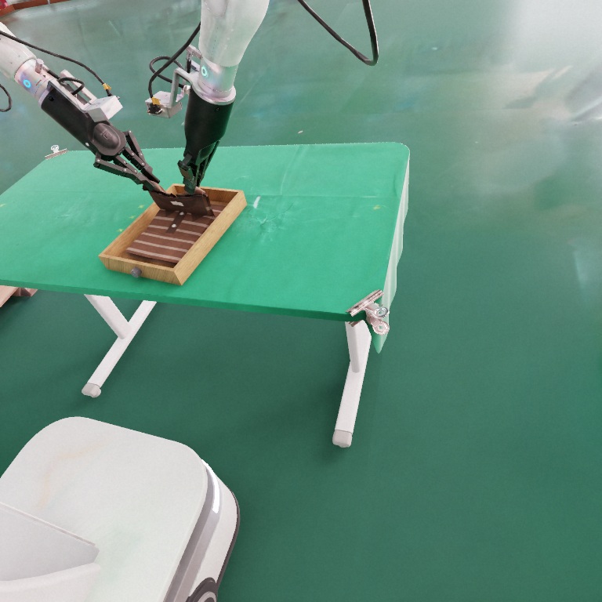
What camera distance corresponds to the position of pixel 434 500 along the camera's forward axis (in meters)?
1.084

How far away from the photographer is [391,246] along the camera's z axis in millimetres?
792

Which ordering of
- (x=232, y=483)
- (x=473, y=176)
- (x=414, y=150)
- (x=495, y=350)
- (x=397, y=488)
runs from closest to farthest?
1. (x=397, y=488)
2. (x=232, y=483)
3. (x=495, y=350)
4. (x=473, y=176)
5. (x=414, y=150)

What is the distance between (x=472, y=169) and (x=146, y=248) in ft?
5.875

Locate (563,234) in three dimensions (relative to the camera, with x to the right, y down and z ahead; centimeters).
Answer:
(107.8, -27.2, 166.3)

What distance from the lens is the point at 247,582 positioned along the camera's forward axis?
1.030m

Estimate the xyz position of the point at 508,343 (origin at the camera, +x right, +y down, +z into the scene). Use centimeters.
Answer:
(69.8, 14.4, 136.6)

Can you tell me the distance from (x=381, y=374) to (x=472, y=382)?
0.285 meters

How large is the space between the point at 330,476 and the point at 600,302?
3.646ft

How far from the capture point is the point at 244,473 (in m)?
1.220

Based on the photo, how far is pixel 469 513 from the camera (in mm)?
1050

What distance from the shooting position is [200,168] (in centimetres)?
81.9

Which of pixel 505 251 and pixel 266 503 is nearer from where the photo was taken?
pixel 266 503

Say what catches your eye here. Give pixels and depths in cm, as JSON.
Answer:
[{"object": "silver binder clip", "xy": [368, 302], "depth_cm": 69.5}, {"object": "box", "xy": [114, 260], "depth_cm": 85.3}]

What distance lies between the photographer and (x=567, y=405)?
119.5cm

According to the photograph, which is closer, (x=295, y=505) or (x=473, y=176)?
(x=295, y=505)

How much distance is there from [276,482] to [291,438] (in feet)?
0.450

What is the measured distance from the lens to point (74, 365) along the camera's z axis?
1.625 metres
